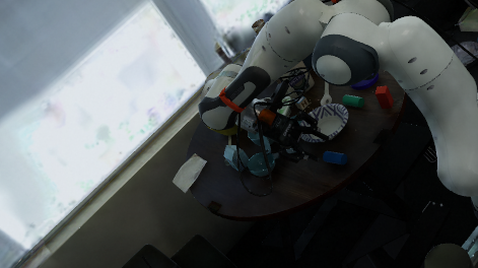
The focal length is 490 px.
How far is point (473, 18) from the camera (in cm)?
234.8
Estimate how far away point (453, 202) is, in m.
2.318
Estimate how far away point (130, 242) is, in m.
2.296
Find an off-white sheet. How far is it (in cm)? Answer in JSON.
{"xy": [196, 164], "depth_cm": 163.3}
